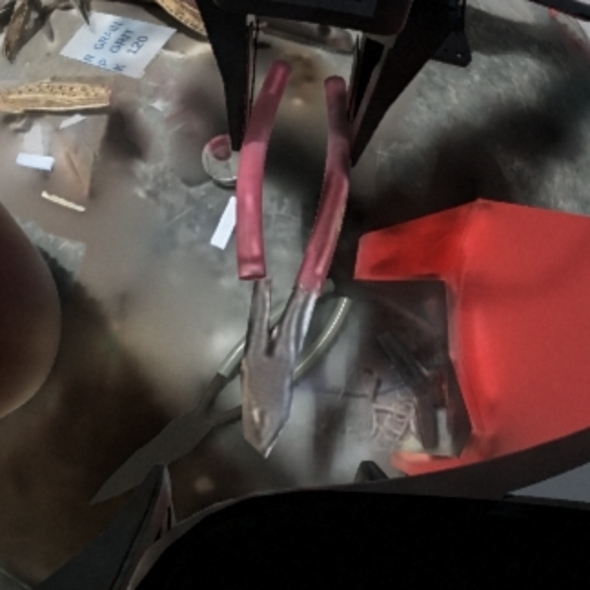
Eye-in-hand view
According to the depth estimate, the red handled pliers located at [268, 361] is 15.1 centimeters from the camera.
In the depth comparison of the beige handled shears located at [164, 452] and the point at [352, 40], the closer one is the beige handled shears located at [164, 452].
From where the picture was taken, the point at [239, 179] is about 16.3 centimeters away.
